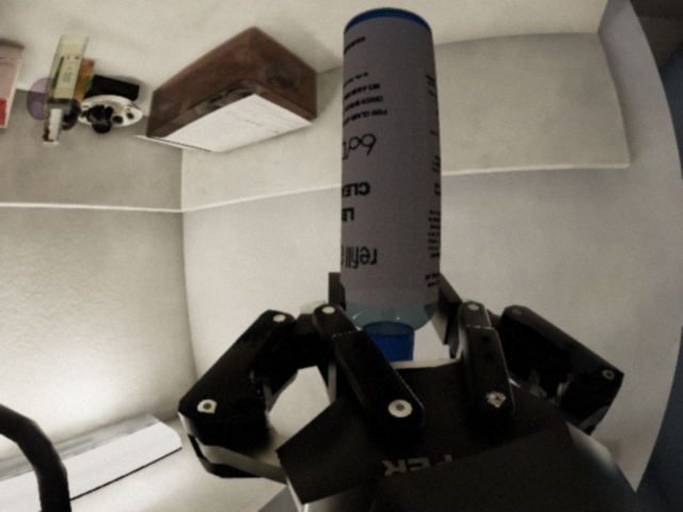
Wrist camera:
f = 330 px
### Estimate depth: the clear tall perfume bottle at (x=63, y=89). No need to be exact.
20 cm

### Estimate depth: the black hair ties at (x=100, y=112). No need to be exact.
30 cm

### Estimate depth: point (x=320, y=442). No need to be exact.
7 cm

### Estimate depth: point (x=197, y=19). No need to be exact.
24 cm

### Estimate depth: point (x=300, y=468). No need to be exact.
6 cm

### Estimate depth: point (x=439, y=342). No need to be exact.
35 cm

